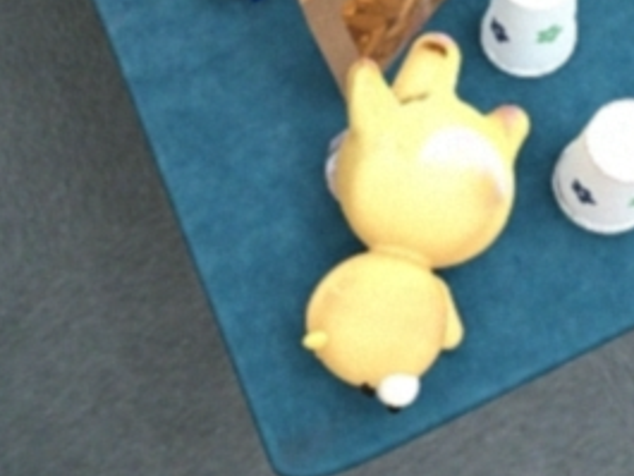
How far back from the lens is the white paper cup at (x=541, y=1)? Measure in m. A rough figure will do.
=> 0.50m.
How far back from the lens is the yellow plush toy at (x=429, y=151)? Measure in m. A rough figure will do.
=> 0.46m.
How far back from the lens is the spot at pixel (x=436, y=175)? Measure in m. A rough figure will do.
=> 0.46m.
